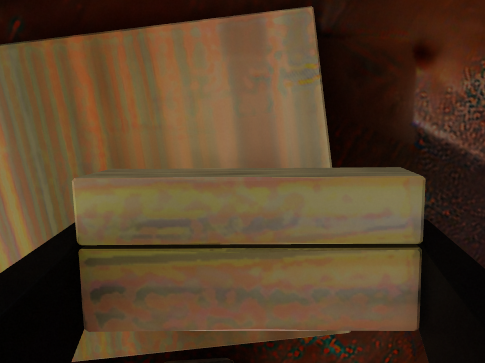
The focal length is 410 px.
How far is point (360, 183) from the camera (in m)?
0.084
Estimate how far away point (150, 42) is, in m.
0.143
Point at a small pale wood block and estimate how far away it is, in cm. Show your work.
Position in the image: (130, 234)
Endpoints: (79, 250), (420, 248)
Apparent size = √((420 − 79)² + (250 − 248)²) = 341 px
Actual size ≈ 7.2 cm
Distance from the camera = focal length × actual size ÷ apparent size = 410 × 7.2 ÷ 341 = 8.7 cm
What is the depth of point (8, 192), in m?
0.151
